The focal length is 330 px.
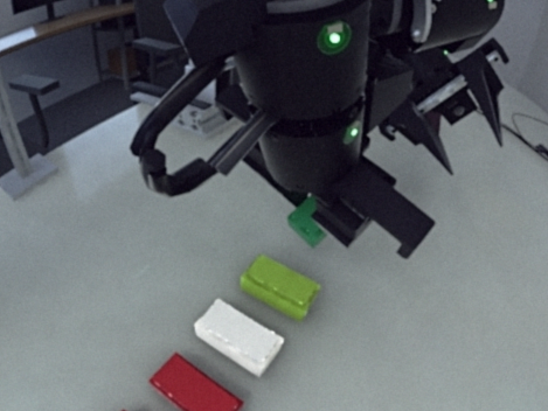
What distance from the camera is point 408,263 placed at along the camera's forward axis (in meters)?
0.338

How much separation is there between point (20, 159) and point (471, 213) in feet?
2.118

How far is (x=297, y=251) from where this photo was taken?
333 millimetres

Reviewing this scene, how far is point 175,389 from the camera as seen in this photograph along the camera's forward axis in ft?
0.626

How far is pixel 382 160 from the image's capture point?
0.494 m

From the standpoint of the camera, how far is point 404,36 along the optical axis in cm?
12.2

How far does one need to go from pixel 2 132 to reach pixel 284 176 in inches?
15.33

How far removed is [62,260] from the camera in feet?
0.931

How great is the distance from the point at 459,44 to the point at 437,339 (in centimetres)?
25.6

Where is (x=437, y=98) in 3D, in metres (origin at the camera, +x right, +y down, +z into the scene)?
(0.168, -0.111, 0.296)

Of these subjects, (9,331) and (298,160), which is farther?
(9,331)

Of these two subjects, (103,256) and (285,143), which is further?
(103,256)

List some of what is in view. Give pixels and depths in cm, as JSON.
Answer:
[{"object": "lime green toy brick", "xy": [272, 288], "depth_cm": 26.8}, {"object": "white toy brick", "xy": [222, 329], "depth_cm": 23.1}]

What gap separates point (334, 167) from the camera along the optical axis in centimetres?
16.3

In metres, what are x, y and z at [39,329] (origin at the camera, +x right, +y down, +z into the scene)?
(-0.210, 0.108, 0.223)

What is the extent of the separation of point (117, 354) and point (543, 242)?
60.0cm

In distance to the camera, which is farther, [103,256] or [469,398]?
[103,256]

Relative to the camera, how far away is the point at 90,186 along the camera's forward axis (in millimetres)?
374
